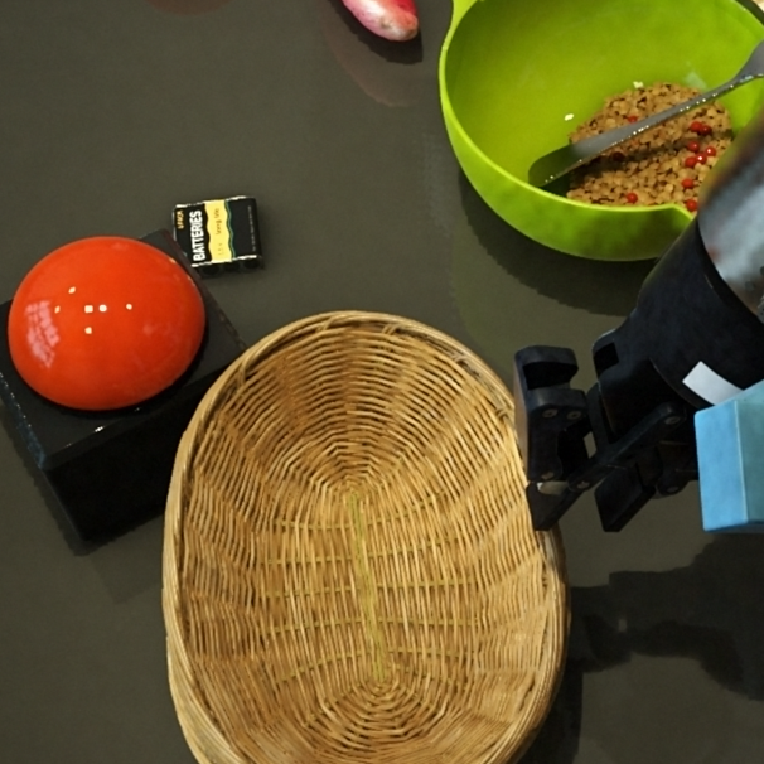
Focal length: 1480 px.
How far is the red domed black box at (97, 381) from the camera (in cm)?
64.9
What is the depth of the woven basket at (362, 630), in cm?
60.0
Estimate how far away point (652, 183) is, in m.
0.802
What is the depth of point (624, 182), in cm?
80.6
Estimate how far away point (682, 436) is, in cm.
57.4
